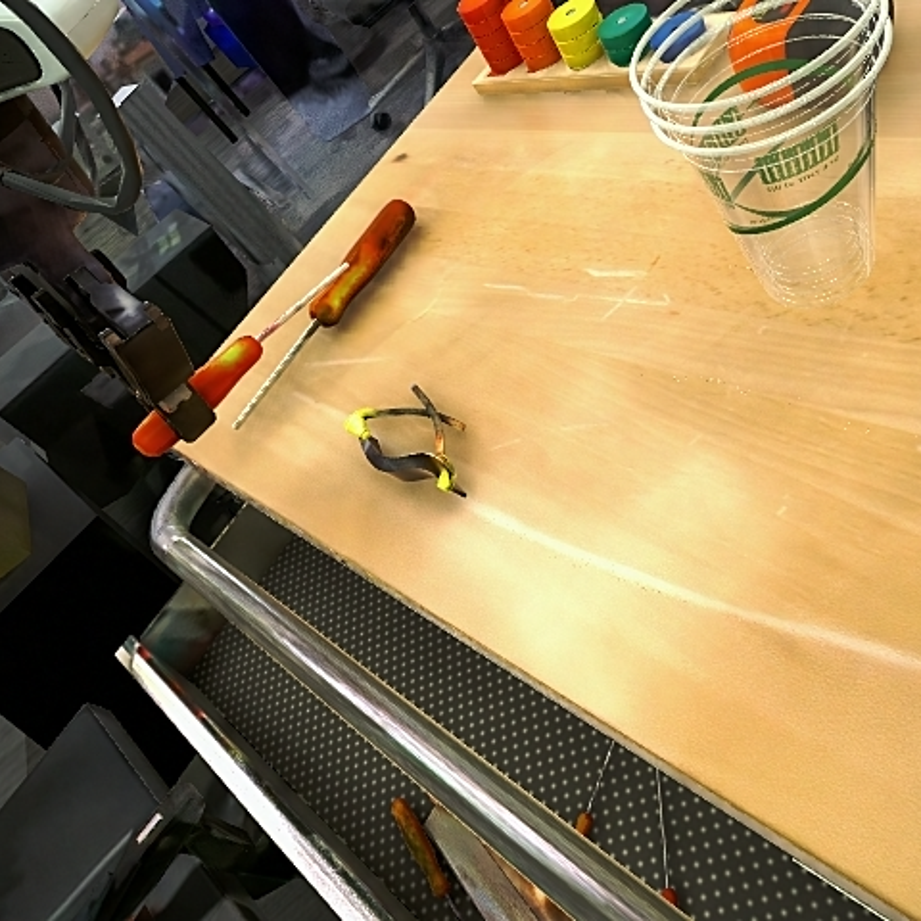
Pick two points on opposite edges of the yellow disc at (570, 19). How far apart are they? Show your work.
Real size ≈ 3.7 cm
Opposite edges: (548, 31), (596, 7)
Apparent size = √((596 − 548)² + (31 − 7)²) = 54 px
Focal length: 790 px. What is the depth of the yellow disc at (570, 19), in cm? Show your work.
Depth = focal length × real size ÷ apparent size = 790 × 3.7 ÷ 54 = 54.1 cm
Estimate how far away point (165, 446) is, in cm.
42.6
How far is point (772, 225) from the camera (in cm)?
32.3
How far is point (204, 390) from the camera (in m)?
0.43
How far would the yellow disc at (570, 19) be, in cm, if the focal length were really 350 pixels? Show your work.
Depth = focal length × real size ÷ apparent size = 350 × 3.7 ÷ 54 = 24.0 cm
